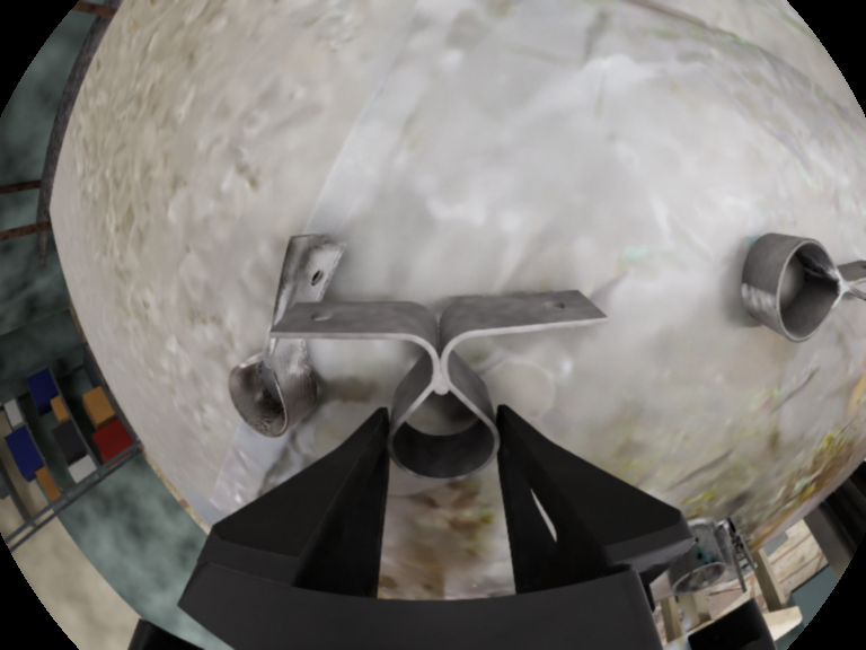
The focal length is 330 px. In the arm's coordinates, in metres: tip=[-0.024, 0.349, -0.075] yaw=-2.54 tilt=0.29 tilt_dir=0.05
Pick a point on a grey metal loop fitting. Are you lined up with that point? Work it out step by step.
Grey metal loop fitting: pixel (290, 379)
Going straight down, the gripper lands at: (452, 396)
Error right in the picture ~ -0.065 m
Error up in the picture ~ 0.007 m
Picture right, in the arm's axes = (cos(yaw), sin(yaw)) = (cos(-2.54), sin(-2.54)) = (-0.824, -0.566)
Picture up, in the arm's axes = (-sin(yaw), cos(yaw)) = (0.566, -0.824)
Move = error right * picture right + error up * picture up = -0.065 * (-0.824, -0.566) + 0.007 * (0.566, -0.824) = (0.058, 0.031) m
Goal = tip + move = (-0.024, 0.349) + (0.058, 0.031) = (0.034, 0.380) m
Distance to move = sqrt(0.058**2 + 0.031**2) = 0.066 m
Lined up (within 0.02 m)? 0.066 >= 0.02, so no
